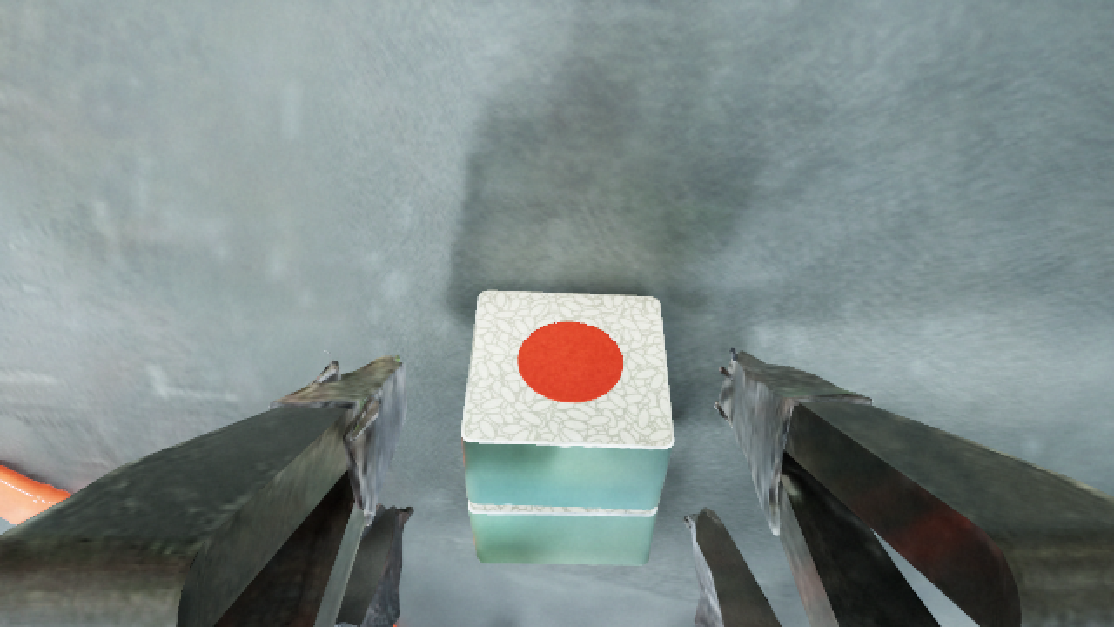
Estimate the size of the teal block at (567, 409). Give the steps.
Actual size: about 4.2 cm
Endpoints: (564, 506), (572, 292)
Size in the image = sqrt((572 - 564)^2 + (506 - 292)^2) = 214 px
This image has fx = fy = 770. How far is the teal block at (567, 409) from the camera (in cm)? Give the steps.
Distance from the camera = focal length * actual size / size in the image = 770 * 4.2 / 214 = 15.1 cm
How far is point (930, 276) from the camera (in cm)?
15.1
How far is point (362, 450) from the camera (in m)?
0.118
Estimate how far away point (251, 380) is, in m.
0.179
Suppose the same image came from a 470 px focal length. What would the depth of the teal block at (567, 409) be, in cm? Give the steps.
Distance from the camera = focal length * actual size / size in the image = 470 * 4.2 / 214 = 9.2 cm
